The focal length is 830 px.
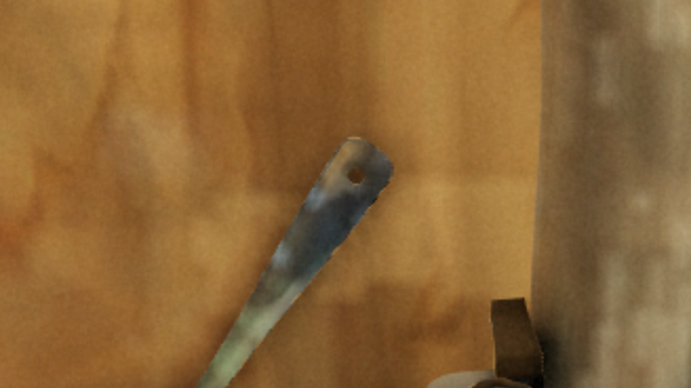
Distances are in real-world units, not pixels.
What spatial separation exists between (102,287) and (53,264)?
1.4 centimetres

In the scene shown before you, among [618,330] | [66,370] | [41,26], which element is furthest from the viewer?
[66,370]

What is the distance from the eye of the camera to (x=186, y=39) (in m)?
0.222

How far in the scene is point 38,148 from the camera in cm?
22.3

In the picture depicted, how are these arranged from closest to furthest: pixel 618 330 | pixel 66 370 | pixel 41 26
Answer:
pixel 618 330, pixel 41 26, pixel 66 370

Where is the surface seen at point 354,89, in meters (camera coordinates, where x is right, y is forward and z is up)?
(0.003, 0.232, 0.029)

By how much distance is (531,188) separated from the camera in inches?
9.75

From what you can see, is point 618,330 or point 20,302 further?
point 20,302

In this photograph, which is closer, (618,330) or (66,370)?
(618,330)

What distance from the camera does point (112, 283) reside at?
0.235m

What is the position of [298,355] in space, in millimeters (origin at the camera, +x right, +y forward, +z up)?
(-14, 248, -48)

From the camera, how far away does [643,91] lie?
12.7cm

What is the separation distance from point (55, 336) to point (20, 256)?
2.4 centimetres

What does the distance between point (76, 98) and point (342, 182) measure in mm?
71

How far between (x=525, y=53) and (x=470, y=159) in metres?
0.034

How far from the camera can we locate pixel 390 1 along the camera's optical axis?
0.228 meters

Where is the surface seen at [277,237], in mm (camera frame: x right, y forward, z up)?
(-19, 239, -12)

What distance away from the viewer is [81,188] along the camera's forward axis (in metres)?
0.227

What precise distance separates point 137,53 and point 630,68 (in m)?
0.137

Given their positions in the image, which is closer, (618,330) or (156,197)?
(618,330)

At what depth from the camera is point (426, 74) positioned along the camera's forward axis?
0.234 m

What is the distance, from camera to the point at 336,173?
232 mm
